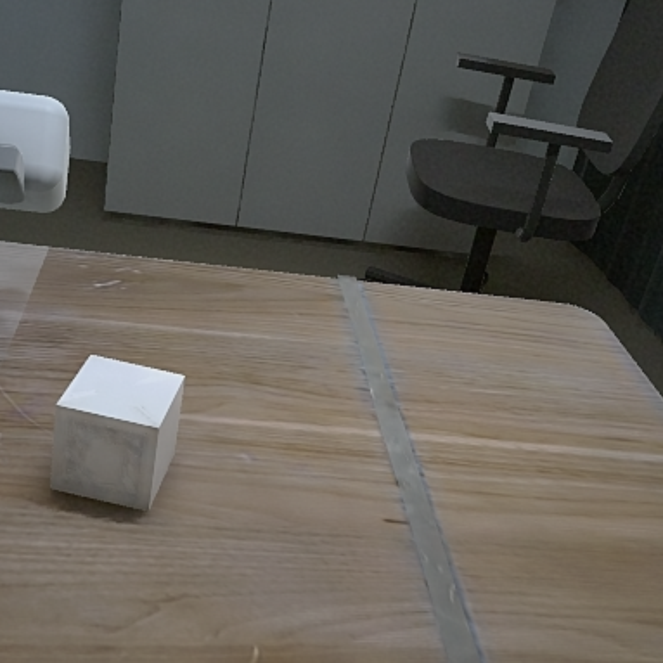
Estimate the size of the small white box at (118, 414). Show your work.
True span ≈ 7.4 cm
Edges: (99, 500), (130, 363)
Span in the image = √((130 − 99)² + (500 − 363)²) = 140 px
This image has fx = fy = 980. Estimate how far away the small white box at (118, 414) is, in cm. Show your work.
Distance = focal length × true span / span in the image = 980 × 7.4 / 140 = 51.8 cm
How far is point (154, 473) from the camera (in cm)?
49.9
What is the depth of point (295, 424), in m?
0.60
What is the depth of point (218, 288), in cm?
74.7
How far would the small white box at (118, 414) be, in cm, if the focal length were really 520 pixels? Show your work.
Distance = focal length × true span / span in the image = 520 × 7.4 / 140 = 27.5 cm
